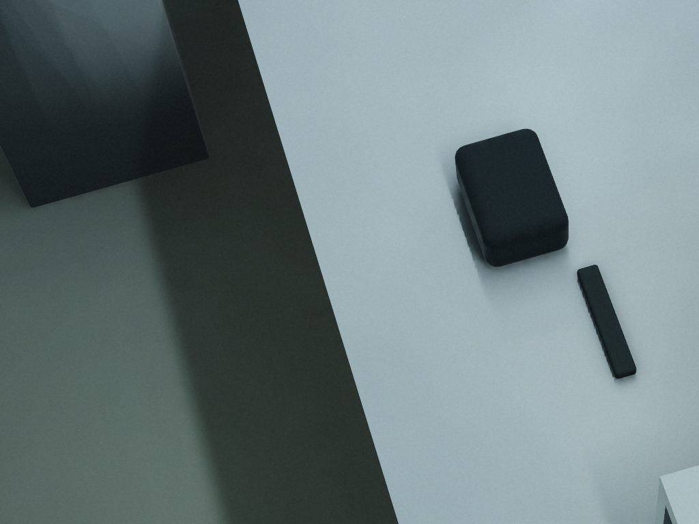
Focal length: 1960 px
Tell me the distance between the black rounded case at (506, 175) and the surface at (696, 498).
49 centimetres
Tell me the distance between the surface at (580, 282) and the surface at (533, 230).
9 centimetres
Tell me the distance between the surface at (694, 473) and the surface at (498, 254).
41 centimetres
Tell me the distance between the surface at (545, 230) and the surface at (493, 249).
6 centimetres
So how far away from us is the black rounded case at (506, 175) in this picture?
222 centimetres
Now determine: the surface at (696, 498) or the surface at (533, 230), which is farther from the camera?
the surface at (533, 230)
Is the surface at (545, 230) less than 330 centimetres from the camera?
yes
